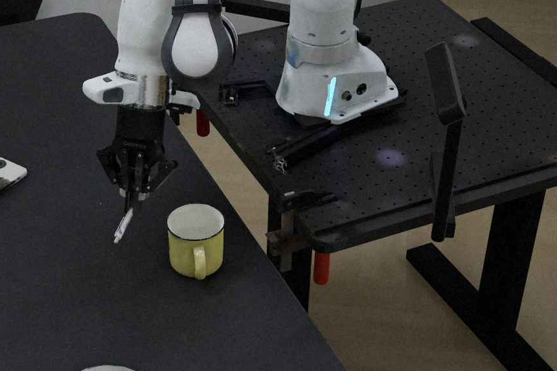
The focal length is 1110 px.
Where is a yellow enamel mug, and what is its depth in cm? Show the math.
Position in the image: (199, 224)
Edges: (168, 241), (223, 241)
Span in pixels = 223 - 168 = 55 px
Physical span ≈ 8.8 cm
Distance = focal length · physical span / span in pixels = 1110 · 8.8 / 55 = 177.6 cm
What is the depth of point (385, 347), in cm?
270.4
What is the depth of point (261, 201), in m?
3.172
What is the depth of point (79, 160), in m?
2.057
